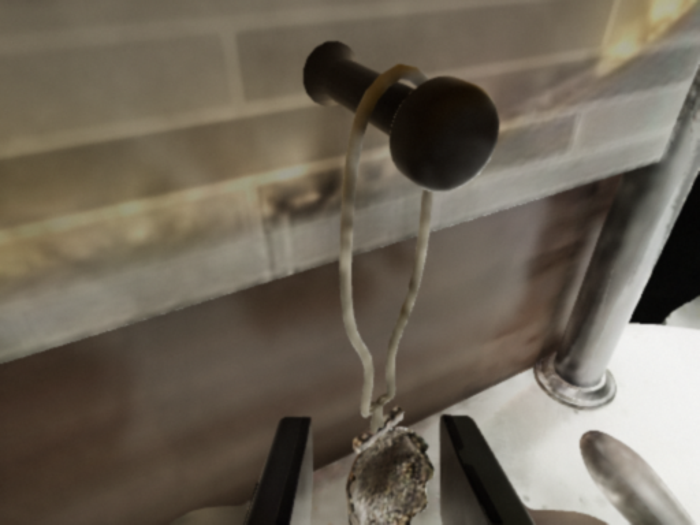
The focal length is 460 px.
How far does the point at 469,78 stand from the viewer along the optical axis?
0.12m

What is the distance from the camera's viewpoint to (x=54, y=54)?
0.08 meters

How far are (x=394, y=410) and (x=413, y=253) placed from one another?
0.06 meters

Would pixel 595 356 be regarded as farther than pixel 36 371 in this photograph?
Yes

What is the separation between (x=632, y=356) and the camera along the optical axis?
11.64 inches

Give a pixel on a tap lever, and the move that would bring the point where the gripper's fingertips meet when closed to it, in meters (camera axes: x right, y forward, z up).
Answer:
[656,499], offset (0.104, 0.068, -0.043)

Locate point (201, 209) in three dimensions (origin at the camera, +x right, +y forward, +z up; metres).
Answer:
(-0.034, 0.106, 0.012)

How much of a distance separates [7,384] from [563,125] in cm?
18.6

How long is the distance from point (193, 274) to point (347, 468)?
16.4cm

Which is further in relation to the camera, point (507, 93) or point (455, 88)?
point (507, 93)

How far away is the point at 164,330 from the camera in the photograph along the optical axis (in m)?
0.15

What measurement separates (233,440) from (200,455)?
0.045ft

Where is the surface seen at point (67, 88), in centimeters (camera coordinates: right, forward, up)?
(-5.0, 8.3, 3.1)

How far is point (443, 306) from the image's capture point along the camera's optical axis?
0.21 metres

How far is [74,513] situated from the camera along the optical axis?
17.3cm

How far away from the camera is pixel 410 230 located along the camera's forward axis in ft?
0.46

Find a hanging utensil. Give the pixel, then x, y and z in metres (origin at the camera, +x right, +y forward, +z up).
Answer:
(378, 492), at (0.010, 0.158, -0.079)

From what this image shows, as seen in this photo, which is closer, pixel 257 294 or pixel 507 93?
pixel 507 93

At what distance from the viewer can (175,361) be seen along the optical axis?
0.515 ft
